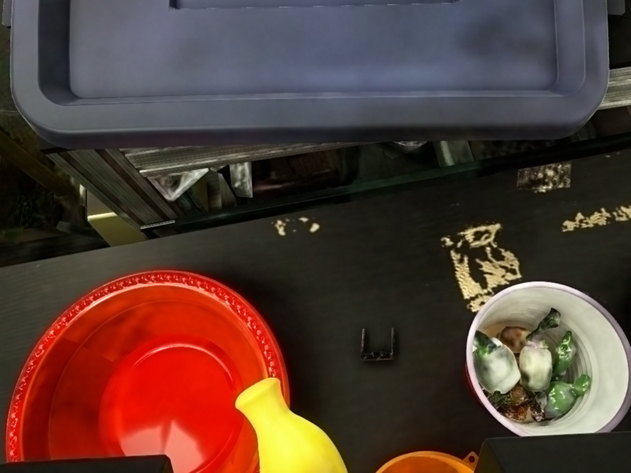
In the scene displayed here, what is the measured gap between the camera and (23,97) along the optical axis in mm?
267

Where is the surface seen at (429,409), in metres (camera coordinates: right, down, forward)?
(0.077, 0.117, 0.325)

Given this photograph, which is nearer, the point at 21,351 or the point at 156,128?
the point at 156,128

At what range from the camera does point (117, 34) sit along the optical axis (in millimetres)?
294

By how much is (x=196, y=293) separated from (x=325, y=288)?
97mm

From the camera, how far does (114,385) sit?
1.127 feet

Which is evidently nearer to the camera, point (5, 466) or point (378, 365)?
point (5, 466)

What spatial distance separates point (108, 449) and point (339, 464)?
0.25m

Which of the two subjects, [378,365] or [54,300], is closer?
[378,365]

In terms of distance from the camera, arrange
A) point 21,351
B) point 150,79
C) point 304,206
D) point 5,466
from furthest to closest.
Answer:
point 304,206 > point 21,351 > point 150,79 > point 5,466

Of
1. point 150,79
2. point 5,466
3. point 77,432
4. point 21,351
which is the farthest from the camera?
point 21,351

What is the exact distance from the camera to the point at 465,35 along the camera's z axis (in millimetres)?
305

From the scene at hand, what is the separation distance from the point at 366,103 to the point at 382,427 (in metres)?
0.21

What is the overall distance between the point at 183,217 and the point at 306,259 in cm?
14.0

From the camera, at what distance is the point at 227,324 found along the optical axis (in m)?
0.33

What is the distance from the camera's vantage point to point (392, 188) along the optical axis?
0.44 metres

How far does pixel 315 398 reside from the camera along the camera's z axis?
33.3 centimetres

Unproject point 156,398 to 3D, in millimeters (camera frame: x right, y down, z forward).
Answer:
(-112, 114, 340)

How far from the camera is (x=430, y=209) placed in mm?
375

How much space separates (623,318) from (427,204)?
0.513ft

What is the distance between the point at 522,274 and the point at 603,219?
7.7 cm

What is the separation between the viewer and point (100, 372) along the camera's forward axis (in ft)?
1.10

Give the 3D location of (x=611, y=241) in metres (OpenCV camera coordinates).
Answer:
(0.218, 0.003, 0.355)
